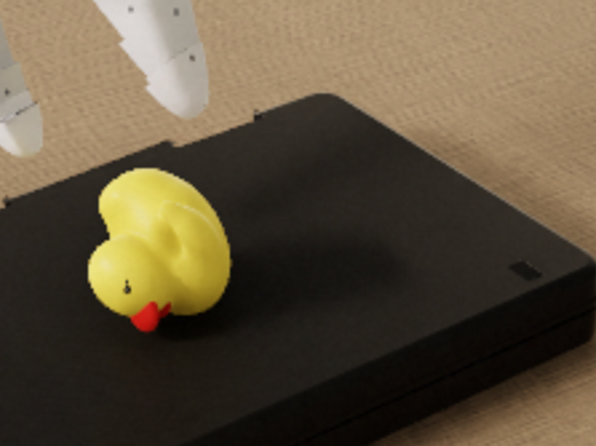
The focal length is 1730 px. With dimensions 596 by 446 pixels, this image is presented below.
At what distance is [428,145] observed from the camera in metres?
0.486

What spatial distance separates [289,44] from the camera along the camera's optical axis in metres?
0.541

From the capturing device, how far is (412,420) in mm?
380

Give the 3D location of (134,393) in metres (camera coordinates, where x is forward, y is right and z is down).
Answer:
(0.359, -0.034, 0.035)

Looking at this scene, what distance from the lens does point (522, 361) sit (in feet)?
1.293

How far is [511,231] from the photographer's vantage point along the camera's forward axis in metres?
0.411

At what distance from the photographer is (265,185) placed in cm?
42.9

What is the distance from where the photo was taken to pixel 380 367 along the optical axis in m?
0.368

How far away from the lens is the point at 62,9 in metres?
0.565

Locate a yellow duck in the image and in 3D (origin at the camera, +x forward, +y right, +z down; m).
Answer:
[164,260], at (0.369, -0.029, 0.008)

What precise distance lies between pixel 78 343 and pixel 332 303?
2.25 inches

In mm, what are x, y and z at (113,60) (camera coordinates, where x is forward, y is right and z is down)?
(534, -57, -51)
